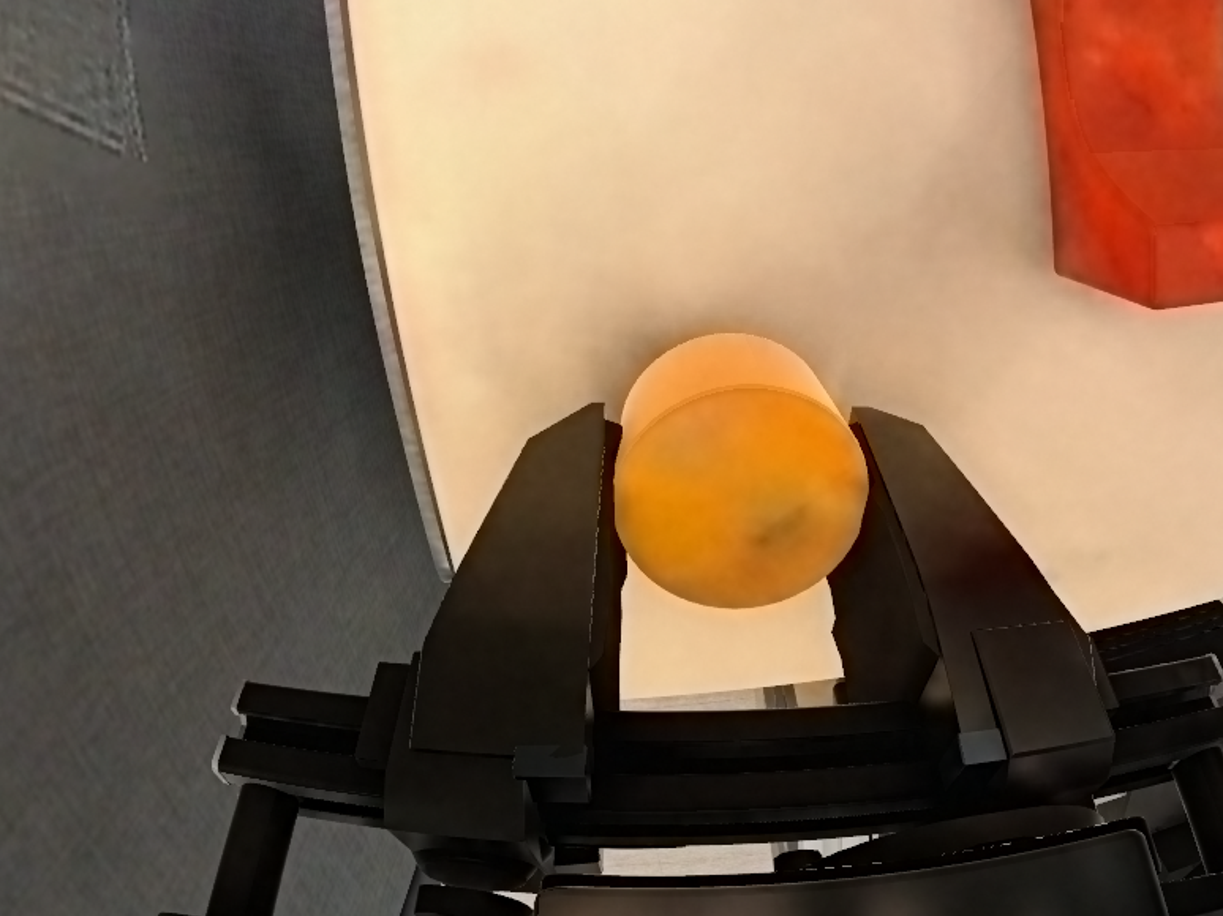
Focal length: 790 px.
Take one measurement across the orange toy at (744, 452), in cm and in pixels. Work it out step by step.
Real size ≈ 3.2 cm
Opposite edges: (723, 607), (761, 338)
Size in pixels = √((761 − 723)² + (607 − 338)²) = 272 px
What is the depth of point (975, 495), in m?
0.077
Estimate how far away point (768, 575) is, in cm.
8.3
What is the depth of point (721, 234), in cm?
10.8
